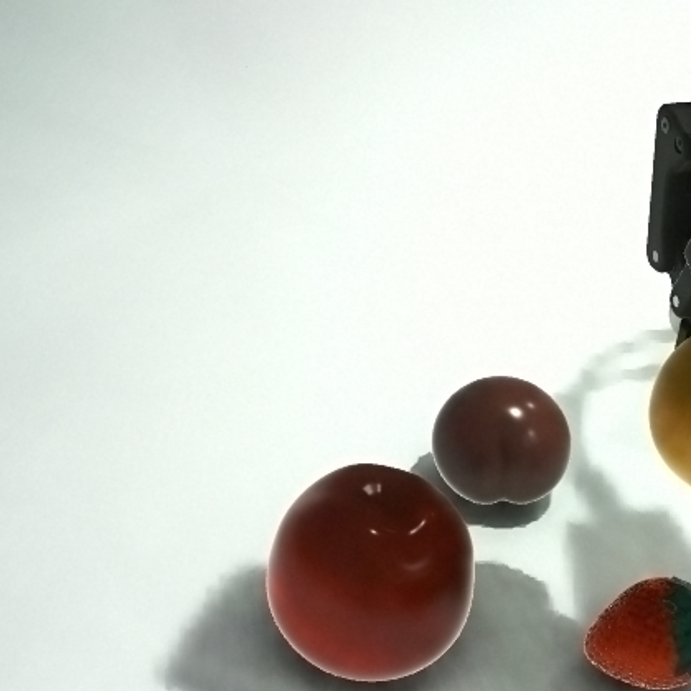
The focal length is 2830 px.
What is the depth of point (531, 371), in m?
1.175
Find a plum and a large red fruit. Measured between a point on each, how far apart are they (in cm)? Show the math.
Plum: at (512, 419), depth ≈ 107.4 cm
Large red fruit: at (347, 569), depth ≈ 97.3 cm
Difference in the image plane ≈ 7.8 cm
Depth difference = 107.4 - 97.3 = 10.1 cm
Straight-line distance = √(difference in the image plane² + depth difference²) = √(7.8² + 10.1²) = 12.8 cm
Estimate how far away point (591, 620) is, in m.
1.061
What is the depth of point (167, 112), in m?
1.282
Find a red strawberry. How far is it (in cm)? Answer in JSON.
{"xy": [685, 640], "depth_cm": 101.2}
